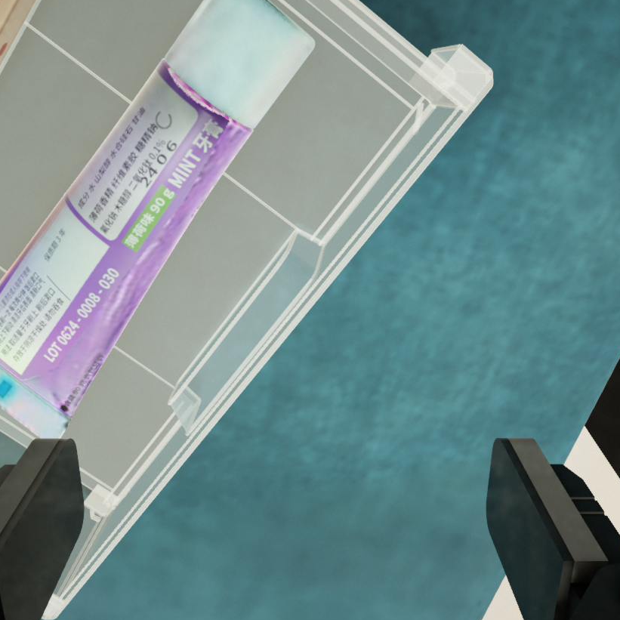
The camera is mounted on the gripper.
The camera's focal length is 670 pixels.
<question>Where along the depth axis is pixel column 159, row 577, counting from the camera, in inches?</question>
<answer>It's roughly 11.2 inches from the lens.</answer>
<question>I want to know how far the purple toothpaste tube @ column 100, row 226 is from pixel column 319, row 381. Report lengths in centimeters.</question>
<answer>~9.8 centimeters</answer>
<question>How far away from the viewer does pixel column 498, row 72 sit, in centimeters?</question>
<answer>21.1 centimeters, roughly.</answer>
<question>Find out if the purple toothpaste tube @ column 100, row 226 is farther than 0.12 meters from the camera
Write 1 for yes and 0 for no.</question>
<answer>1</answer>
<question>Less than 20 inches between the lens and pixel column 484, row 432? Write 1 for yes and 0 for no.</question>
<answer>1</answer>
